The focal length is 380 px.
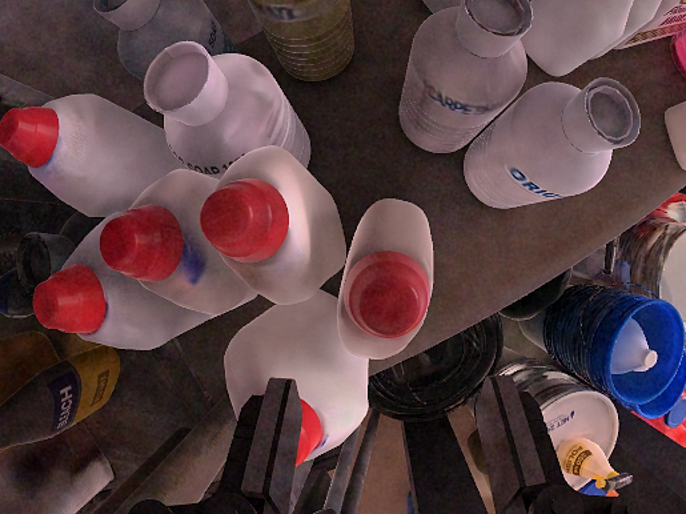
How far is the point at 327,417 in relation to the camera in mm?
159

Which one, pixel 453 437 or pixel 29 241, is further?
pixel 453 437

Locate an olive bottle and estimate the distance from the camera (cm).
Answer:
[299, 1], 23.3 cm

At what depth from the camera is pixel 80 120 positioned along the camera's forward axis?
178mm

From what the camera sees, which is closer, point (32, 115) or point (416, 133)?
point (32, 115)

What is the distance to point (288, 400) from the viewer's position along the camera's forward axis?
0.319ft

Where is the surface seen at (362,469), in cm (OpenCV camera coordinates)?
(3.0, 39.7, 63.7)

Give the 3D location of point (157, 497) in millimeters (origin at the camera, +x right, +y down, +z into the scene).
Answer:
(-134, 170, 212)

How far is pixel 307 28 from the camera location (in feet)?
0.881

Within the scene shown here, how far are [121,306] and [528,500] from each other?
186mm

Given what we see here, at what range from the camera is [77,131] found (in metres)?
0.175

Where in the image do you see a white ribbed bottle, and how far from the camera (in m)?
(441,123), 0.278 m

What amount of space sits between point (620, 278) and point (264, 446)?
1.257 meters

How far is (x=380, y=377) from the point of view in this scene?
3.236 feet

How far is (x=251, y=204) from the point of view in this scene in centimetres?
12.8

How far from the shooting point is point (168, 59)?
18.9cm

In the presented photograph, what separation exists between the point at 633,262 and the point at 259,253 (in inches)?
46.13

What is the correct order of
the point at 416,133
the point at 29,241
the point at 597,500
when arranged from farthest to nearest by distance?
1. the point at 416,133
2. the point at 29,241
3. the point at 597,500

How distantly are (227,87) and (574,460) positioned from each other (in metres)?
0.915
